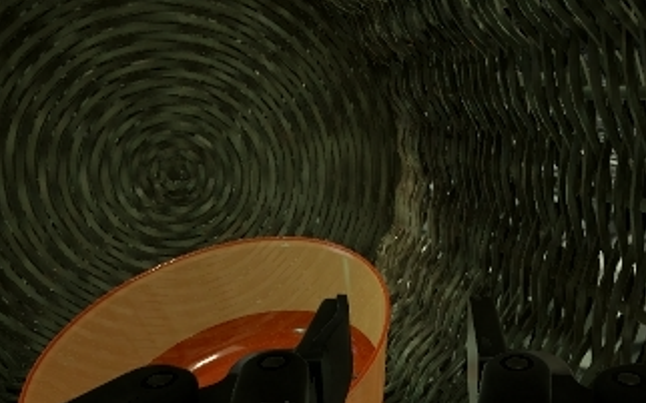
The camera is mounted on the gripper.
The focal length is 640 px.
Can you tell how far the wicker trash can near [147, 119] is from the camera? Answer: 258 mm
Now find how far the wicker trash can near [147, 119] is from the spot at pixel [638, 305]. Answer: 189 mm
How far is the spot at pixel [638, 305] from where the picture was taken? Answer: 155 mm
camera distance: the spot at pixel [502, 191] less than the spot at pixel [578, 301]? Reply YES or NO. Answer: NO
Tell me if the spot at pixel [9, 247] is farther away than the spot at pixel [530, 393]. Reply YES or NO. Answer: YES
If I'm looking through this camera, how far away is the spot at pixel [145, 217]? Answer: 267 mm
